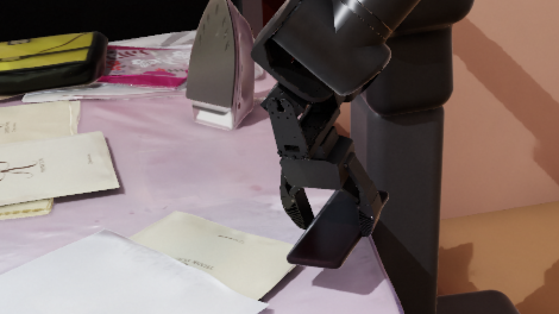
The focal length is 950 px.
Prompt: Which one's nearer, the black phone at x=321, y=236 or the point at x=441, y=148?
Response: The black phone at x=321, y=236.

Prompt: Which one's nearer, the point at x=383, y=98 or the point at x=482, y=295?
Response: The point at x=383, y=98.

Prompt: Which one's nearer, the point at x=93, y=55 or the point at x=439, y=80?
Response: The point at x=439, y=80.

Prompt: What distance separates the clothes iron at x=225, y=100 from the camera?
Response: 174 cm.

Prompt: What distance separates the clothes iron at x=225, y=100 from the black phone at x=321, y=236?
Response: 56 cm.

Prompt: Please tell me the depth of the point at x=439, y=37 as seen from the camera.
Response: 154 cm.

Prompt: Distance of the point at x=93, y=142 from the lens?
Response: 169 cm.

